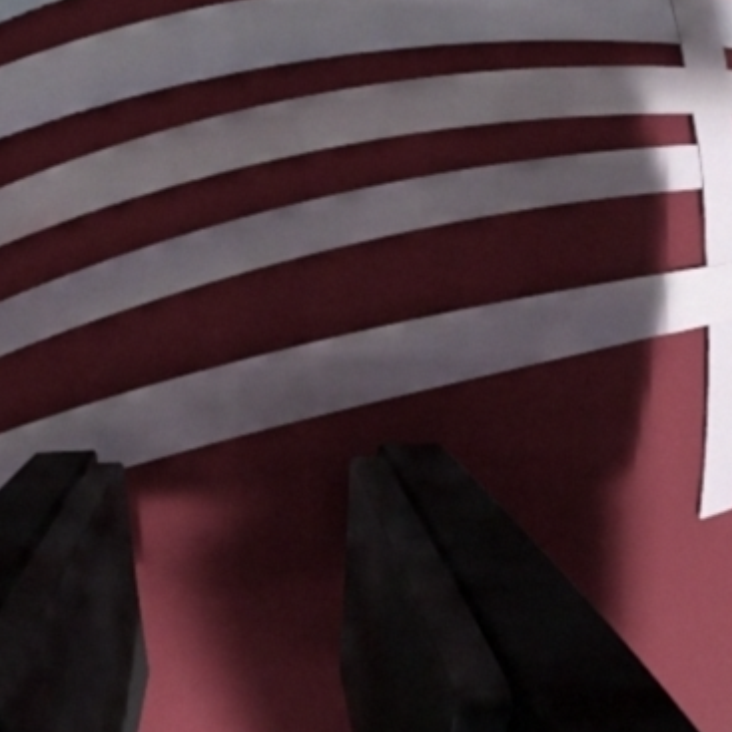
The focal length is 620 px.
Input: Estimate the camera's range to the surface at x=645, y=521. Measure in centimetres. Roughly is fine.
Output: It's roughly 10 cm from the lens.
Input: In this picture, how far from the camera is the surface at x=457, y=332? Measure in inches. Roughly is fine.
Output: I'd say 3 in.
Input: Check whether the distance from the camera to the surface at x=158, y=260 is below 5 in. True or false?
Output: true
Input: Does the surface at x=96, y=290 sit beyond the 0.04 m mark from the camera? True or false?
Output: true
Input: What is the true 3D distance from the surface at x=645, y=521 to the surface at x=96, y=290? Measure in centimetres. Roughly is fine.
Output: Straight line: 9 cm.
